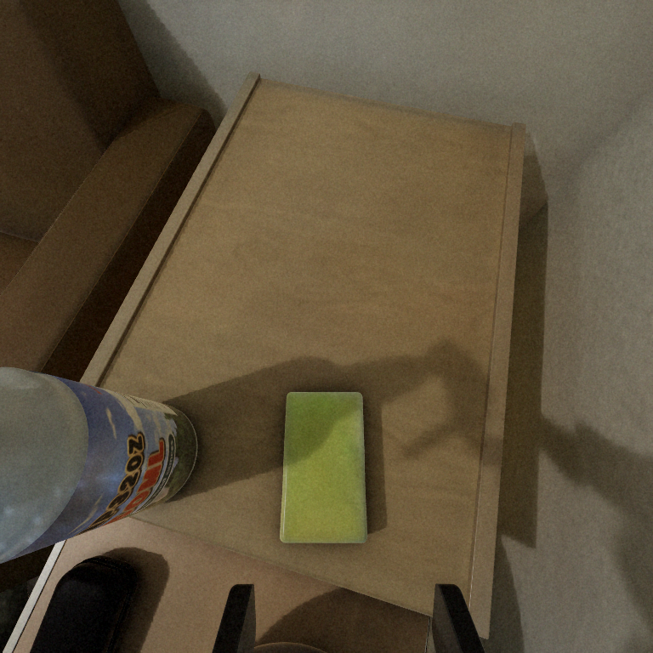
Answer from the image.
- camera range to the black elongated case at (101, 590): 250 millimetres
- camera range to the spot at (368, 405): 298 millimetres
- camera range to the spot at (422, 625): 273 millimetres
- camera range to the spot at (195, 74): 501 millimetres
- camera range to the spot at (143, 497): 208 millimetres
